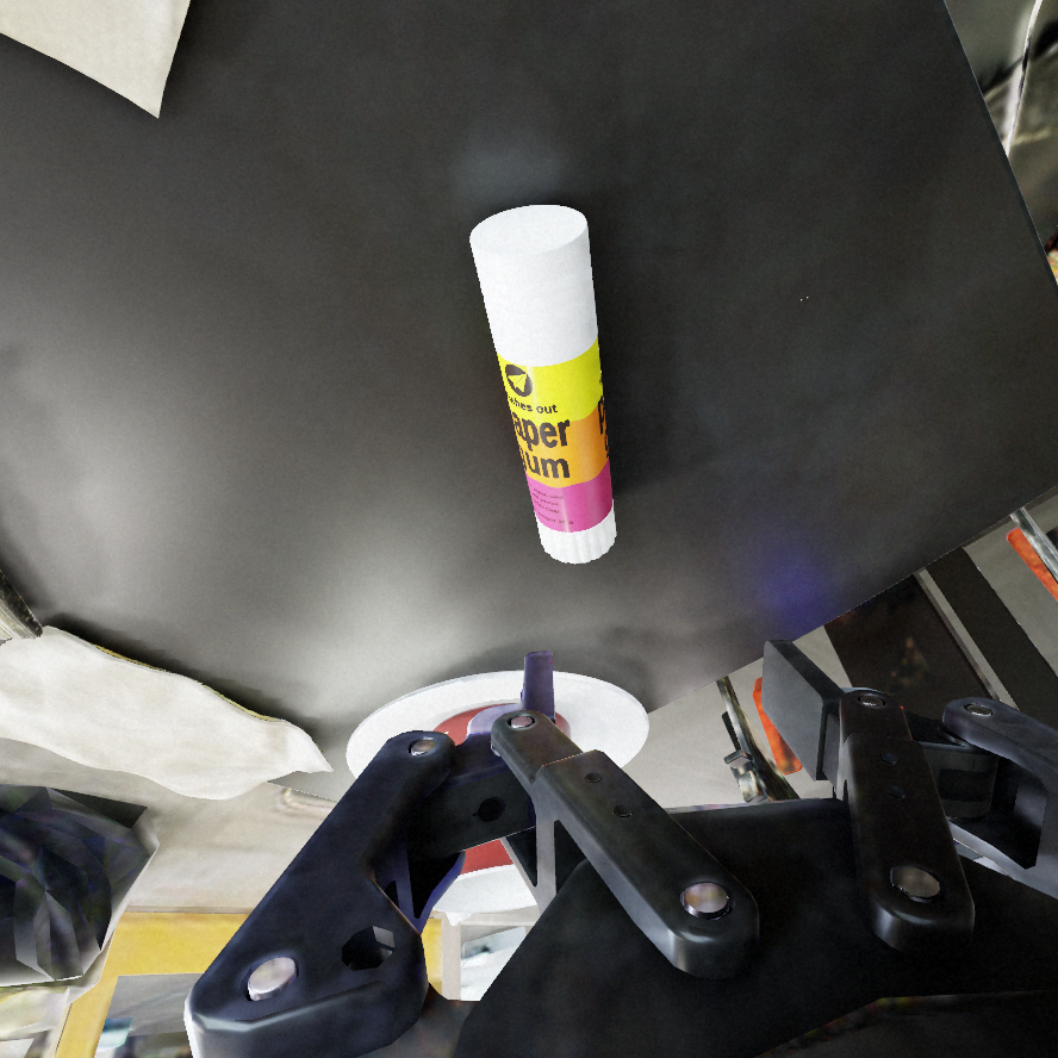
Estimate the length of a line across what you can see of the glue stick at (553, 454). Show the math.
Real size ≈ 2.9 cm
Edges: (523, 460), (607, 446)
Size in the image = √((607 - 523)² + (460 - 446)²) = 85 px
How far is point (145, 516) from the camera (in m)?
0.221
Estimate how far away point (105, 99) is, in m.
0.133
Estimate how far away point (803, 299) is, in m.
0.195
